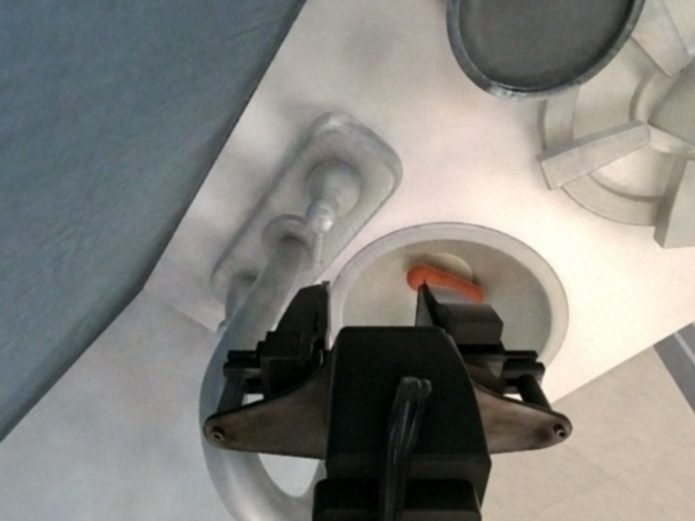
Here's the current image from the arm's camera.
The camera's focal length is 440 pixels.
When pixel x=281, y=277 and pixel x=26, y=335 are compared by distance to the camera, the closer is pixel x=26, y=335.
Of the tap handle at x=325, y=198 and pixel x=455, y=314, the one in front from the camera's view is pixel x=455, y=314.
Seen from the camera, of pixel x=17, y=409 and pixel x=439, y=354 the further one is pixel x=17, y=409.
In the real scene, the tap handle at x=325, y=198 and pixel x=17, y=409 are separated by 182 mm, point to point.
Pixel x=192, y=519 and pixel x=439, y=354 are 227 mm apart.
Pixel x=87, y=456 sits 239 mm from the camera.
